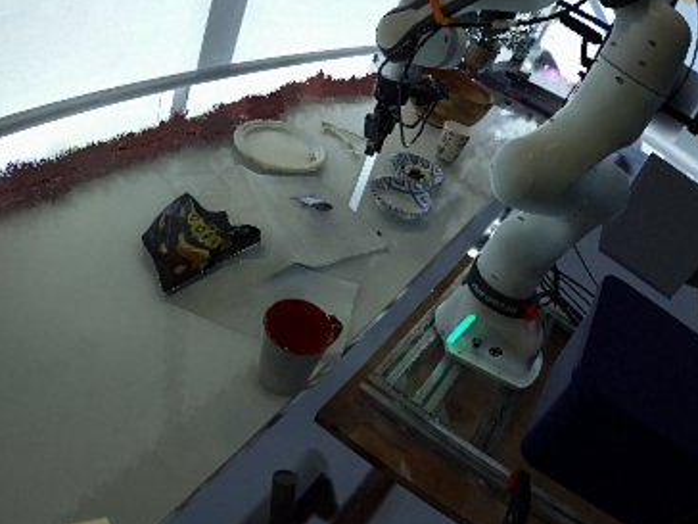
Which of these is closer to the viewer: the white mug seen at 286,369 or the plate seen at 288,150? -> the white mug
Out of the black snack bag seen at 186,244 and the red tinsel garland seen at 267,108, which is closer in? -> the black snack bag
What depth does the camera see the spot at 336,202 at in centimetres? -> 101.2 cm
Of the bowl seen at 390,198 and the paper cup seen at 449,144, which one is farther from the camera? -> the paper cup
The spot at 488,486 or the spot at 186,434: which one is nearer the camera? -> the spot at 186,434
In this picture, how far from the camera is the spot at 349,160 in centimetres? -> 116.9 cm
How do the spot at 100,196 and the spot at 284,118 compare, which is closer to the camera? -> the spot at 100,196
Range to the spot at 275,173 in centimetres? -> 102.4 cm
